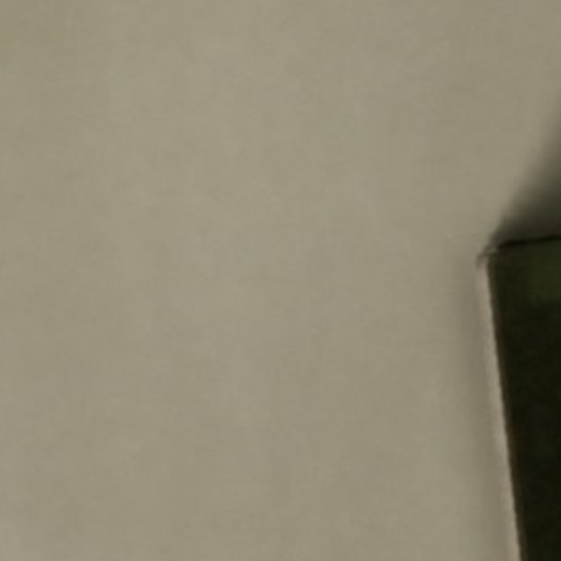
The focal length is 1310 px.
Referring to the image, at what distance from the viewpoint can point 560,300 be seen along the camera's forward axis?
18.3 cm

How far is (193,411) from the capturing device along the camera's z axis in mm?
219

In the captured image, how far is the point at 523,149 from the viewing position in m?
0.214

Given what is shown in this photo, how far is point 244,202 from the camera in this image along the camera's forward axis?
218 mm

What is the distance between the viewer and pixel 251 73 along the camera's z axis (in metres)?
0.218

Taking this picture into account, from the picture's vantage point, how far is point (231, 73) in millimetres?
218

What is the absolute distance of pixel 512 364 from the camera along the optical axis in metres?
0.184

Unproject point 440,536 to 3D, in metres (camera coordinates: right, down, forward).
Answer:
(0.026, 0.042, 0.216)

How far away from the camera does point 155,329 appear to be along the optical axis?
220 mm

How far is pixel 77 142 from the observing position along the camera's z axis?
8.68 inches

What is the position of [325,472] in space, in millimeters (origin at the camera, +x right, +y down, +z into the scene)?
(8, 32, 218)

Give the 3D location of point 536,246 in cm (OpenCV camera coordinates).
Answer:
(3.6, -0.5, 18.3)

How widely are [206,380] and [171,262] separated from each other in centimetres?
2.0
